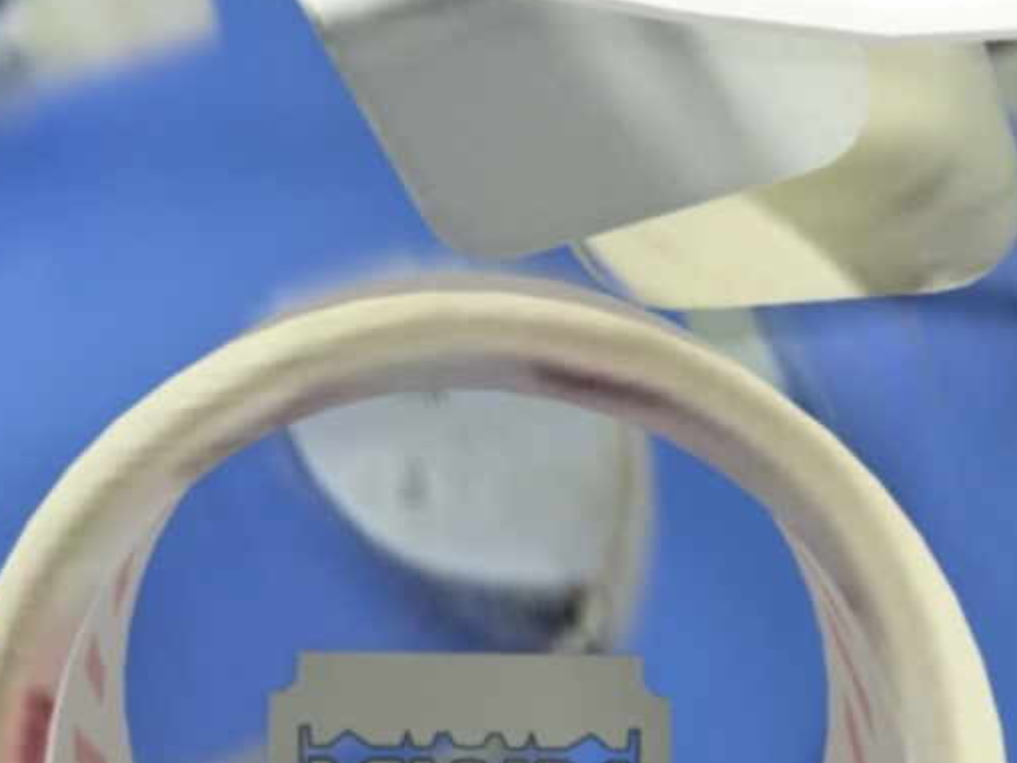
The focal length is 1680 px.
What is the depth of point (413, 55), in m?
0.10
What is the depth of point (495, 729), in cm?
17.3
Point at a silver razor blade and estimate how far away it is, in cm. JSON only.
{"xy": [395, 681], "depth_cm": 17.2}
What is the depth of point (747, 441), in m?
0.14
